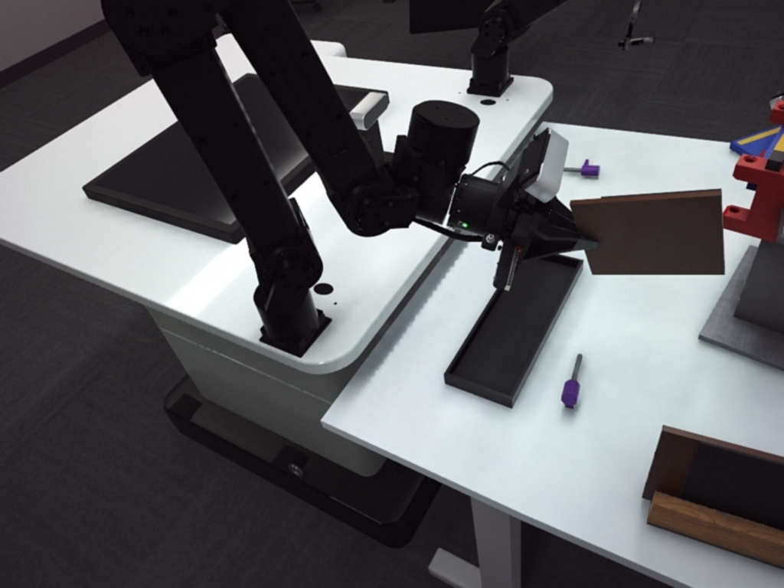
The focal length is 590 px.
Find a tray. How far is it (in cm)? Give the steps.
Pixel: (501, 379)
Edges: (485, 307), (547, 338)
Span in the image = sqrt((547 - 485)**2 + (338 - 307)**2) = 69 px
Actual span ~ 8.7 cm
Depth = focal length * actual span / span in the image = 590 * 8.7 / 69 = 74.4 cm
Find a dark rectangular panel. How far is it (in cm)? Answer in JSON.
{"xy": [668, 227], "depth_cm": 54.5}
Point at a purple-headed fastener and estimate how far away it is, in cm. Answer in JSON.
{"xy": [568, 390], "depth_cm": 61.7}
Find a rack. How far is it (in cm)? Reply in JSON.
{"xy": [733, 532], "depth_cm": 49.7}
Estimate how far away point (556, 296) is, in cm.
76.1
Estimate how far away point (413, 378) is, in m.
0.707
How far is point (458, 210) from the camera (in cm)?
58.4
